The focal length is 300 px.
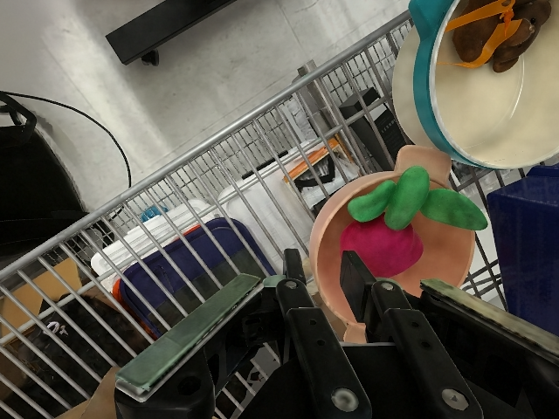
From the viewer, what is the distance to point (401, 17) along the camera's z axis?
0.703 feet

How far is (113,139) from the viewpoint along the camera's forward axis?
88.7 cm

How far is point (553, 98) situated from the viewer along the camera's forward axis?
219mm

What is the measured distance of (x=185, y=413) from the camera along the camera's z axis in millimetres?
67

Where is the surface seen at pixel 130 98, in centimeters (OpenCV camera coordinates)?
(-43.8, -32.8, 86.8)

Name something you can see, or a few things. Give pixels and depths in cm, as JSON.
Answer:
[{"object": "magenta plush vegetable", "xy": [371, 229], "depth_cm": 20.6}]

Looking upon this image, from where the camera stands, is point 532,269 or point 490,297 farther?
point 490,297

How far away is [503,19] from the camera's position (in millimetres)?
208

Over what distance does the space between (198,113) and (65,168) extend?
0.439 meters

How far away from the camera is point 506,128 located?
0.797ft

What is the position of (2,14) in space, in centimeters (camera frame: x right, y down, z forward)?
(-73.4, -51.7, 78.1)

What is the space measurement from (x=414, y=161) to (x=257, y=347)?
0.495ft

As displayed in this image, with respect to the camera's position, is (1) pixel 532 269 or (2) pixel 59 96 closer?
(1) pixel 532 269

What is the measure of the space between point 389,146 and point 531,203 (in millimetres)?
538

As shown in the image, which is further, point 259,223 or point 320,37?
point 320,37

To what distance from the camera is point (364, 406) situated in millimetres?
65

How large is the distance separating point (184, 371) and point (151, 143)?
94.0 centimetres

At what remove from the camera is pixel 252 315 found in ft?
0.365
